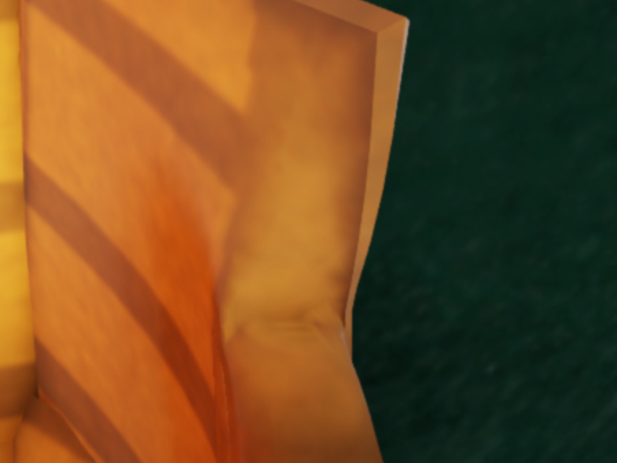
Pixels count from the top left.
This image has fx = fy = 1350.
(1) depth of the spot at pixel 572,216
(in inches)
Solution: 8.3 inches
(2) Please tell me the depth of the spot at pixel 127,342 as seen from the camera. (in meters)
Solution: 0.146 meters
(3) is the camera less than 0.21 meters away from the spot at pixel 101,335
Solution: yep
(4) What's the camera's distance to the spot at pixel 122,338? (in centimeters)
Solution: 14.7 centimeters
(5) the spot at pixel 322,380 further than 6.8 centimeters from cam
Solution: yep
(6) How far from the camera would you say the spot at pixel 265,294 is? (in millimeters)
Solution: 112 millimeters
